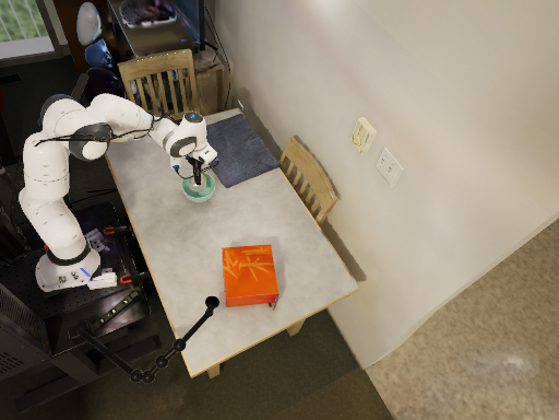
Is the wooden chair at column 162, row 60 less than 5 ft away from where the picture was taken? True or false? Answer: False.
Is it the spot at pixel column 387, row 361 or the long black bar at column 132, row 299 that's farther from the camera? Answer: Probably the spot at pixel column 387, row 361.
What's the distance to the spot at pixel column 317, row 392 from the camera position? Answer: Depth: 6.7 ft.
Say the depth of the spot at pixel column 388, row 364. Answer: It's about 7.2 ft away.
Estimate depth: the spot at pixel column 84, row 399. Answer: Roughly 6.2 ft.
Quick one: depth of the orange cardboard box at column 256, row 265? Answer: 4.9 ft or so.
How far does the spot at pixel column 430, row 356 lie from the point of view of this shot? Answer: 7.4 ft.
